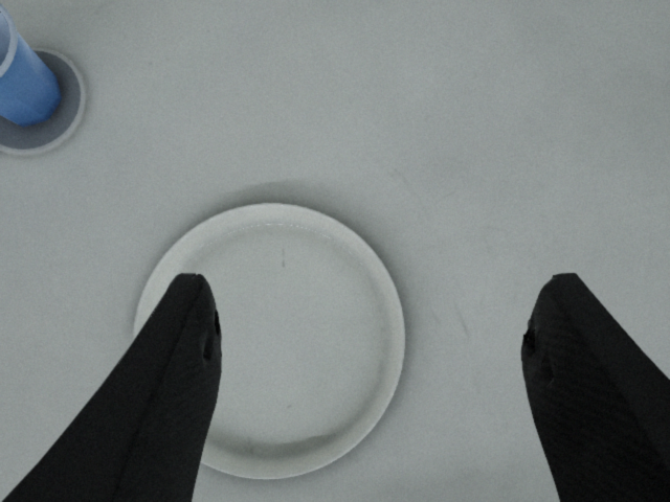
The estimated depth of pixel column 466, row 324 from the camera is 38 cm.
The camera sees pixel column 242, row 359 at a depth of 37 cm.
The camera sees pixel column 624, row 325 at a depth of 37 cm.
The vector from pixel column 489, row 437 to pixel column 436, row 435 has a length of 4 cm.
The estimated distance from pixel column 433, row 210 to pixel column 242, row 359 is 18 cm.
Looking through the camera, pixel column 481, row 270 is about 38 cm away.
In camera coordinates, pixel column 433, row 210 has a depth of 39 cm.
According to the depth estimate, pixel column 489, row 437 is 36 cm from the camera.
